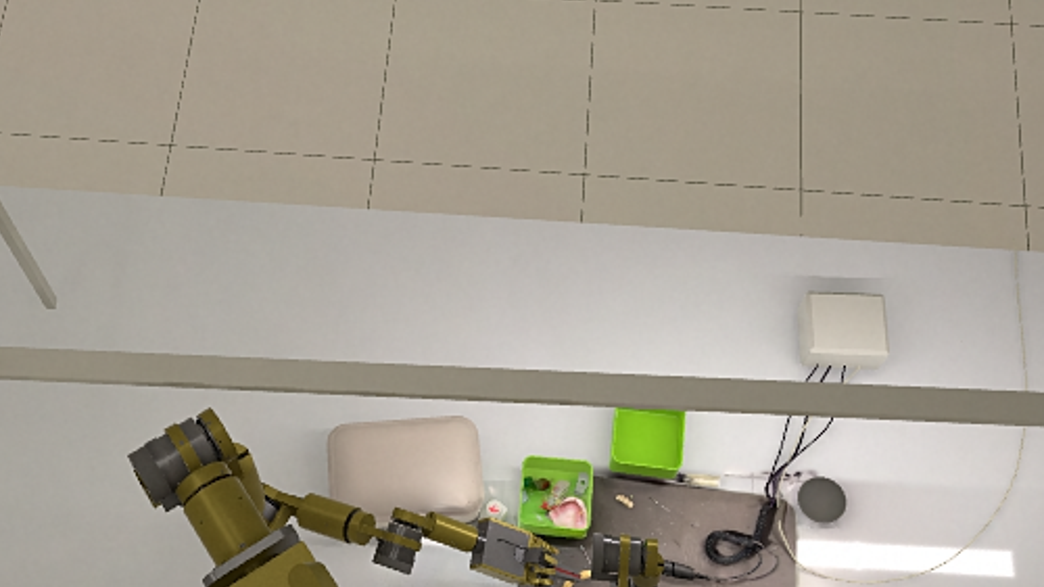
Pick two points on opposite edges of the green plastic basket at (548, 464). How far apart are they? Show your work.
True size ≈ 14.8 cm
Opposite edges: (552, 534), (559, 457)
Size in the image = √((559 - 552)² + (534 - 457)²) = 77 px
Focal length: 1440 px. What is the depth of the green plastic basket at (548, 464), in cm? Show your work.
Depth = focal length · true size / size in the image = 1440 · 14.8 / 77 = 276.8 cm
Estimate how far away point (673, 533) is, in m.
2.721
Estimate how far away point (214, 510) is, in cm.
226.1
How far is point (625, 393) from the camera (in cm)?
230.7
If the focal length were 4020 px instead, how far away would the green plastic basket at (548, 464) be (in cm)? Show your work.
Depth = focal length · true size / size in the image = 4020 · 14.8 / 77 = 772.7 cm
